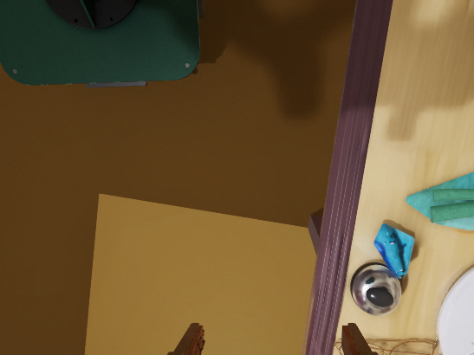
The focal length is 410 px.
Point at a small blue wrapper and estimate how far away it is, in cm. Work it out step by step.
Pixel: (392, 253)
Edges: (373, 241), (409, 259)
Apparent size = √((409 − 373)² + (259 − 241)²) = 40 px
Physical size ≈ 5.7 cm
Distance from the camera = focal length × physical size / apparent size = 410 × 5.7 / 40 = 58.4 cm
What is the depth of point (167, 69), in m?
1.019
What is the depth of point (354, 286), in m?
0.574
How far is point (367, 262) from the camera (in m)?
0.583
